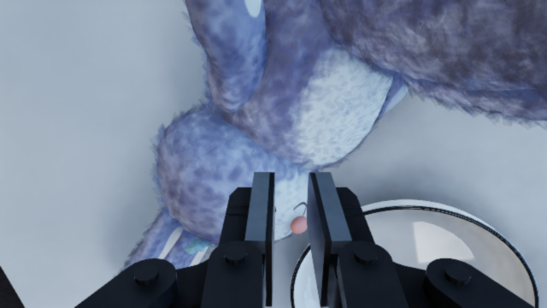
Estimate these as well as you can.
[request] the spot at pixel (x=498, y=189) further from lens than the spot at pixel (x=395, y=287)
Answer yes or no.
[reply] Yes.
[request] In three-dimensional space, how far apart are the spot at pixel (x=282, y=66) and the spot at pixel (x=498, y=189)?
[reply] approx 201mm
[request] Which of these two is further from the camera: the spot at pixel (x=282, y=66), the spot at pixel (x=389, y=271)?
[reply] Probably the spot at pixel (x=282, y=66).
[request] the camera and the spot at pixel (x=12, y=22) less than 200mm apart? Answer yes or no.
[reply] No.
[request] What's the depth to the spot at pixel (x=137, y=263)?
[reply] About 89mm.
